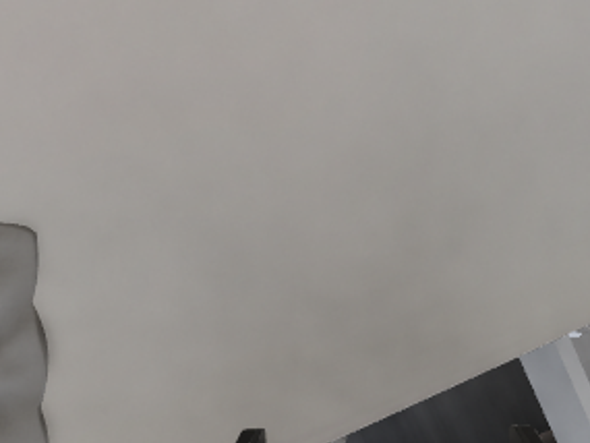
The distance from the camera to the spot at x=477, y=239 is 172 mm.
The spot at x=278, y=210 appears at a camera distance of 190 mm.
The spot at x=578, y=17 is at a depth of 159 mm.
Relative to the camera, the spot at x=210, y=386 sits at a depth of 201 mm.
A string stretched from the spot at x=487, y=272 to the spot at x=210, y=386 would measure 145 mm.
